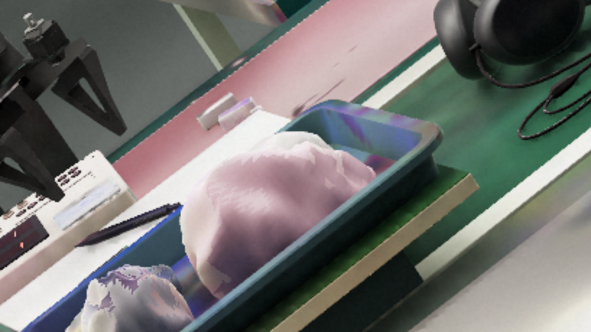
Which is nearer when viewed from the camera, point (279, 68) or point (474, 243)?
point (474, 243)

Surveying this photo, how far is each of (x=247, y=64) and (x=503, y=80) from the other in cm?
53.4

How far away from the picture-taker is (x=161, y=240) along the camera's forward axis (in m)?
2.763

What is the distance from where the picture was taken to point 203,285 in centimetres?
267.7

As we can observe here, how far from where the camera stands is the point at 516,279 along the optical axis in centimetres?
248.9

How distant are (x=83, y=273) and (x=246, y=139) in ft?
0.616

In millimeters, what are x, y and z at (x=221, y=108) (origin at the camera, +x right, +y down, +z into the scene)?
(-71, -55, 3267)

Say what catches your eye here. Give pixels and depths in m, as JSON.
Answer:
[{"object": "black headset", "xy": [466, 22], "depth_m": 2.883}]

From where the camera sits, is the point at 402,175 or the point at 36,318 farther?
the point at 36,318

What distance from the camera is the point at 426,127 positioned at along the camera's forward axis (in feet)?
8.496

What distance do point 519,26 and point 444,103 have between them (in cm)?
12.9

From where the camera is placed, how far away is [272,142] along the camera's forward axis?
2.727m

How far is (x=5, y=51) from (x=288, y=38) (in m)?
0.533

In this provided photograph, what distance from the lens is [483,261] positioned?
2563mm

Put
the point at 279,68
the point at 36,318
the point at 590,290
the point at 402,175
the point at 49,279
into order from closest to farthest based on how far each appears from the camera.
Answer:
the point at 590,290
the point at 402,175
the point at 36,318
the point at 49,279
the point at 279,68

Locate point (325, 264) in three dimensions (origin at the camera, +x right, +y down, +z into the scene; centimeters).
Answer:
(2.3, 7.4, 255.8)

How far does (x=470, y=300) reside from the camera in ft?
8.220

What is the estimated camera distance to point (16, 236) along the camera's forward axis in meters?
3.063
